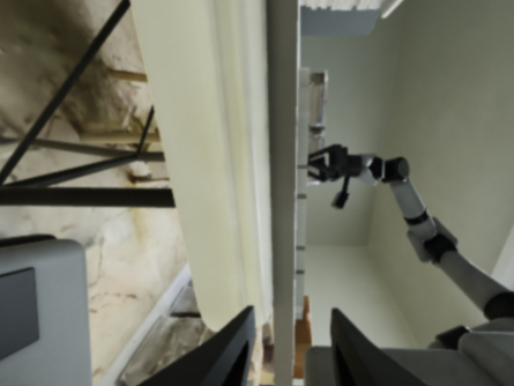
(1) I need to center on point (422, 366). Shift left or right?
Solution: right
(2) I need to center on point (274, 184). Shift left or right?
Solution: left
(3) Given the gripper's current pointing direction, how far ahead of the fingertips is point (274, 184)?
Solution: 7.3 centimetres
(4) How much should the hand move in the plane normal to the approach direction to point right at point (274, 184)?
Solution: 1.5 centimetres to the left, then 5.1 centimetres up
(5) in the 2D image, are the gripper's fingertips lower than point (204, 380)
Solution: no
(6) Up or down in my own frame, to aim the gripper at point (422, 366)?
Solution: down
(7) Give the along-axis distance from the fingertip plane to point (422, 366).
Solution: 18.7 centimetres
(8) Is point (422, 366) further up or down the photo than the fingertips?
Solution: down
